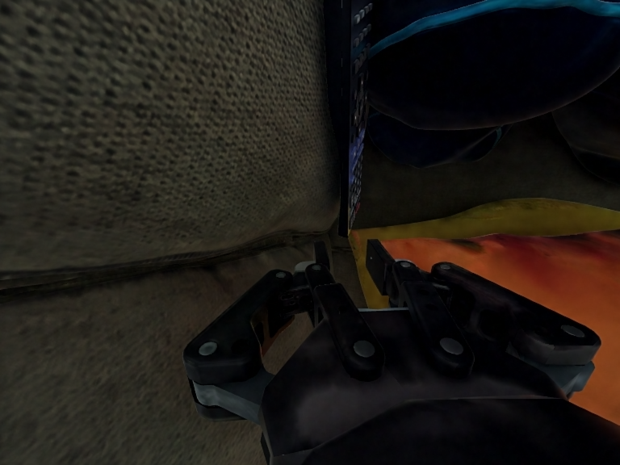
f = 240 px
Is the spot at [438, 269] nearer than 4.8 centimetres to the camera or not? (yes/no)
No
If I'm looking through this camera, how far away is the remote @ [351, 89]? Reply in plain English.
The depth is 13.7 centimetres.
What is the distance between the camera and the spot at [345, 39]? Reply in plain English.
Its depth is about 11.8 centimetres.
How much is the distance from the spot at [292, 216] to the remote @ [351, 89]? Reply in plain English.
Somewhere around 10.2 centimetres.
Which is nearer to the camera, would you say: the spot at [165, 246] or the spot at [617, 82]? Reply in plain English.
The spot at [165, 246] is the nearer one.
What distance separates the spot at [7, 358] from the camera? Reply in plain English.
Around 8.2 centimetres.
